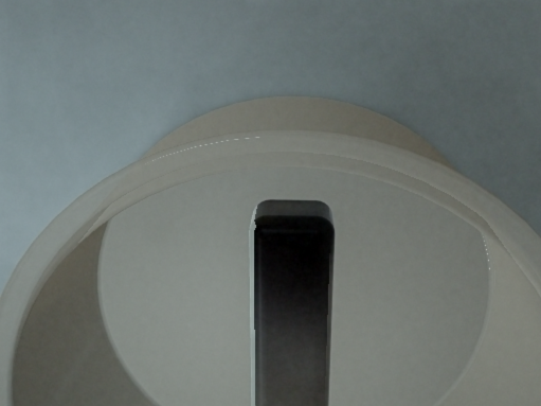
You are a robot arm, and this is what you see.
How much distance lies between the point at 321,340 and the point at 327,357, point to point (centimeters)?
0.5 cm
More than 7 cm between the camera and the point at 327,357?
Yes
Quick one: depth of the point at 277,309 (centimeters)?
13.0 cm
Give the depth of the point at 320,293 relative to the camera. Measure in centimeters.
12.9 cm
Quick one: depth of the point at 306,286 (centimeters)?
12.8 cm
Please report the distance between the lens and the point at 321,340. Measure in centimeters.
13.3 cm
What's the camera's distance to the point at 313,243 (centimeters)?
12.5 cm
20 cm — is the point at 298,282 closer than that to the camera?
Yes
